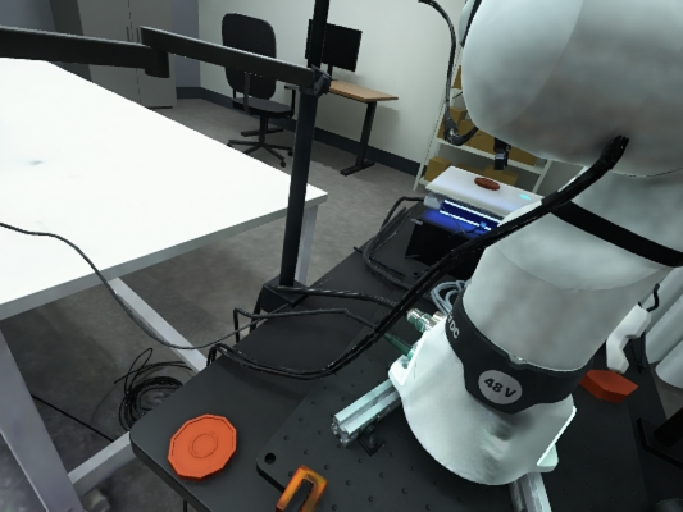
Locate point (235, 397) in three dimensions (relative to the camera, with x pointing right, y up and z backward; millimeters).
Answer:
(-122, -165, -405)

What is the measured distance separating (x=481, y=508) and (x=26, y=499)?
113.3cm

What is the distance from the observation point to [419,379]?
34.7 cm

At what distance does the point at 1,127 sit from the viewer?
947mm

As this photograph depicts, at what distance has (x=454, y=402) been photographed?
305mm

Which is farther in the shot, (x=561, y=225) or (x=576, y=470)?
(x=576, y=470)

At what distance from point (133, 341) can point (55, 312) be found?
1.130 ft

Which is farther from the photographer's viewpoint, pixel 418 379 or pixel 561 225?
pixel 418 379

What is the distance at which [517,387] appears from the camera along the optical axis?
0.862ft

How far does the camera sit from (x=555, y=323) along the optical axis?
0.766ft

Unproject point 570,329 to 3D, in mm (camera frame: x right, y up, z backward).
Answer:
(160, -51, -232)

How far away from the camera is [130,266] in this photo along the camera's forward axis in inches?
23.21

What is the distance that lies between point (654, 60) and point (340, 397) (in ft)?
1.299

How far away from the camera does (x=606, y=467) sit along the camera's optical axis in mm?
394

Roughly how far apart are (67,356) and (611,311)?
5.094 feet

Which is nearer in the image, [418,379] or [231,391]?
[418,379]

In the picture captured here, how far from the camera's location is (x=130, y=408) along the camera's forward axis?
1101 mm

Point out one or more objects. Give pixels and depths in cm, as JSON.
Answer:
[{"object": "black cable", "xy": [374, 298], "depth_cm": 50.1}, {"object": "orange disc", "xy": [192, 449], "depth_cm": 34.2}]
